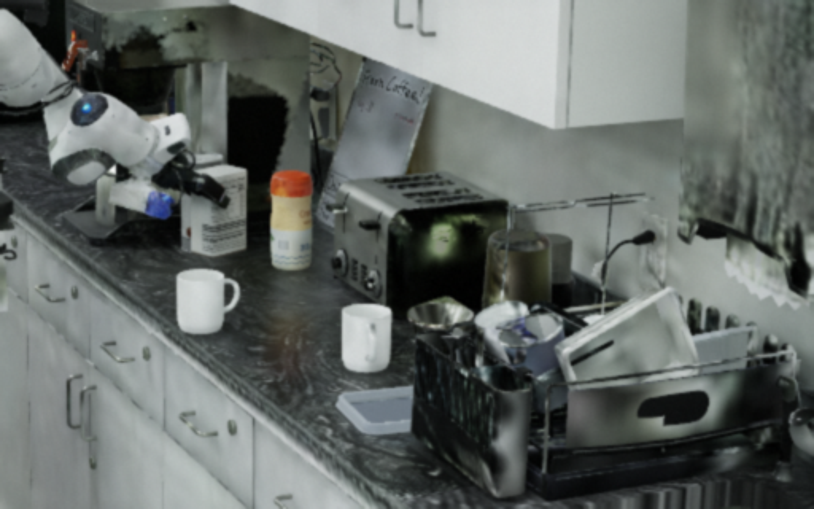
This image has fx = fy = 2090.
(1) What is the real-world size of the creamer bottle at x=299, y=226 at its longest in feet?
Solution: Approximately 0.4 feet.
(2) Is it the creamer bottle at x=299, y=226 or the cutlery caddy at x=477, y=417 that's closer to the camera?
Solution: It's the cutlery caddy.
(3) Pick the farther one: the cabinet door at x=123, y=468 or the dish rack at x=663, y=430.
Solution: That would be the cabinet door.
(4) Please give distance of the white mug at x=196, y=287 from the cutlery caddy at x=477, y=417. Use feet.
Solution: Somewhere around 2.6 feet.
